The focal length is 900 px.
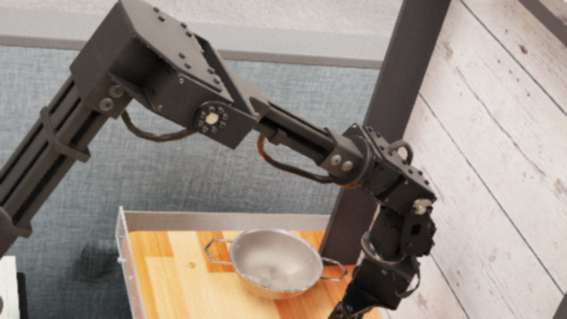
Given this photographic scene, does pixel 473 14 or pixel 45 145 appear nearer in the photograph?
pixel 45 145

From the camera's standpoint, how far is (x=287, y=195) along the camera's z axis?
1036mm

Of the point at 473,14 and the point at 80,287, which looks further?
the point at 80,287

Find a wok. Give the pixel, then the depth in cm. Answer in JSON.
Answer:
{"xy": [286, 264], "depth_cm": 97.3}

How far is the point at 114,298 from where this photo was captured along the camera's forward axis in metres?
1.057

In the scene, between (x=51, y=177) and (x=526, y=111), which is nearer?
(x=51, y=177)

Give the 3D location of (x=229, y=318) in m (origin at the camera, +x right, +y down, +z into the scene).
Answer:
(-0.053, 0.157, 0.892)

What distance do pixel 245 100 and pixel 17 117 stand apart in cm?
36.5

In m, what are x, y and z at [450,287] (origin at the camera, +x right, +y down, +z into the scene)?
(0.150, 0.115, 0.815)

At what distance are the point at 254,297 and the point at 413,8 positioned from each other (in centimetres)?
33.3

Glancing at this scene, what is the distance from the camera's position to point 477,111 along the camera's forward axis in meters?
0.779

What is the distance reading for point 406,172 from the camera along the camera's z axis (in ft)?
2.387

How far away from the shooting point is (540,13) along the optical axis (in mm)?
623

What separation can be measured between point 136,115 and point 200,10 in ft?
5.997

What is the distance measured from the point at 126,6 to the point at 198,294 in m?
0.412

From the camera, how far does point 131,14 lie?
0.563 m

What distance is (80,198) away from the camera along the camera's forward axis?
3.146 ft

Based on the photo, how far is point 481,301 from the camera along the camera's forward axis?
0.767 metres
